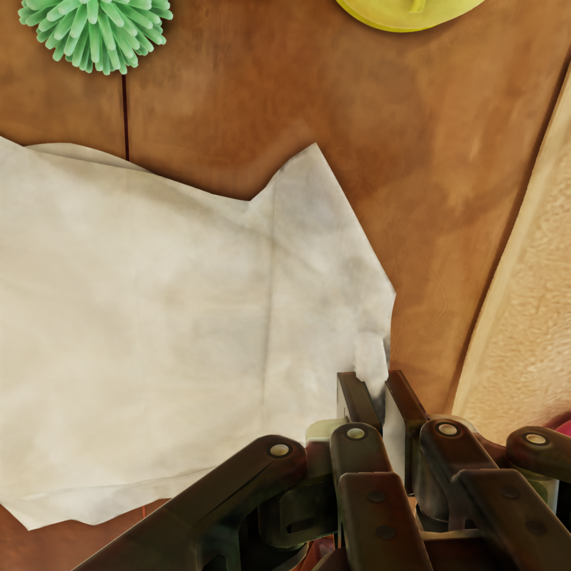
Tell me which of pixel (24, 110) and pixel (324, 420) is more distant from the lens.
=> Pixel (24, 110) is farther.
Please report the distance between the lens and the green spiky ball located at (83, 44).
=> 13.2 centimetres or so.
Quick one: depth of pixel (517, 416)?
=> Estimated at 22.9 centimetres.
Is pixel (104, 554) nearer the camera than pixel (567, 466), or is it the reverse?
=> pixel (104, 554)
